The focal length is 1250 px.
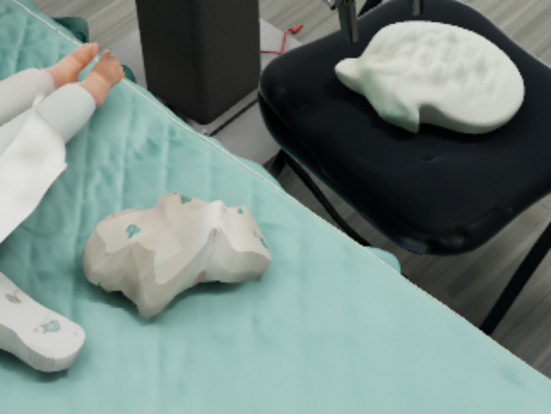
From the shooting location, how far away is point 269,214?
4.380 feet

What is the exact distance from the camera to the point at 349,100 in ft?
5.85

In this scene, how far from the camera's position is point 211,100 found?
2200 mm

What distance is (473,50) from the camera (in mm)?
1787

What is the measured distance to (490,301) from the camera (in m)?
2.05

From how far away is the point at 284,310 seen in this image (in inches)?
49.21

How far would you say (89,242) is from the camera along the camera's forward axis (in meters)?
1.26

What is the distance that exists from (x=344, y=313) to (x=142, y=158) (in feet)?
1.01

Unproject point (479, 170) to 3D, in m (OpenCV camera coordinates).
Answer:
(0.275, -0.049, 1.690)

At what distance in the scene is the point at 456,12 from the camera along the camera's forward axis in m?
1.90

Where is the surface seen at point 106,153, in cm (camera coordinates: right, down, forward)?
(-18.8, -6.0, 140.3)

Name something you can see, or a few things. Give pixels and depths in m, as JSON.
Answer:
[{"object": "printed baby garment", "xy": [170, 257], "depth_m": 1.235}, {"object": "folding chair", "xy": [411, 189], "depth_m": 1.664}]
